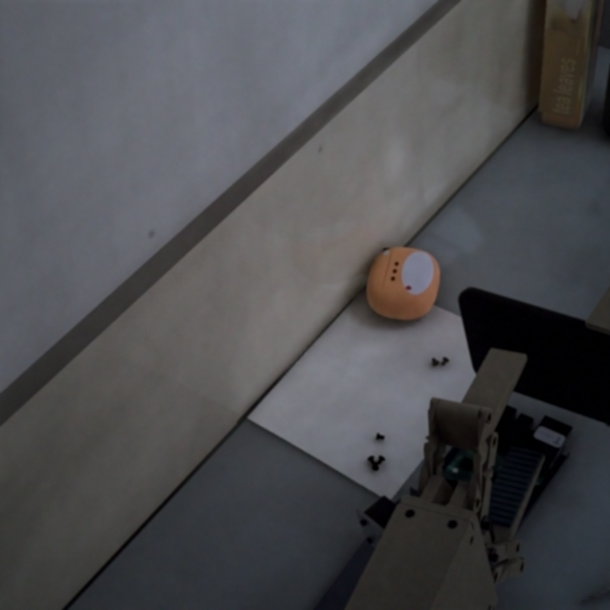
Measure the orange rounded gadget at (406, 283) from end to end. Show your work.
Physical span ≈ 5.4 cm
Edge pixels: (368, 277), (438, 289)
Apparent span = sqrt((438 - 368)^2 + (289 - 277)^2) = 71 px
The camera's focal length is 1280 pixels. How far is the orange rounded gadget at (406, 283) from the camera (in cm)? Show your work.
Depth = focal length * physical span / apparent span = 1280 * 5.4 / 71 = 97.4 cm
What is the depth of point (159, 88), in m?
0.71
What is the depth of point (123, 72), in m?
0.68
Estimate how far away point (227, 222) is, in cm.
80.4
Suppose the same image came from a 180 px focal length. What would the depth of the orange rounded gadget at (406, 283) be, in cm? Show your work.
Depth = focal length * physical span / apparent span = 180 * 5.4 / 71 = 13.7 cm
